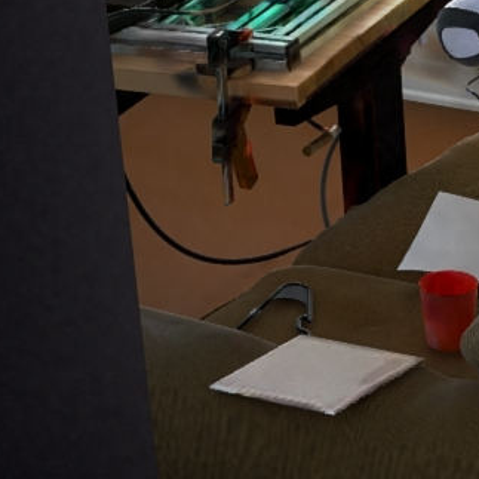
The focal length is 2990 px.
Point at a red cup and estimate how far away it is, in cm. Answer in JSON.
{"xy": [448, 303], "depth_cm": 375.7}
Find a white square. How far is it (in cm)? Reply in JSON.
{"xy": [281, 377], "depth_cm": 318.9}
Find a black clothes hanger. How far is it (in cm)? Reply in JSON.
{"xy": [286, 291], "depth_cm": 394.4}
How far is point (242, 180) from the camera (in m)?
4.093
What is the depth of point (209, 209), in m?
5.457
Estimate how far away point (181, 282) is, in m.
5.170
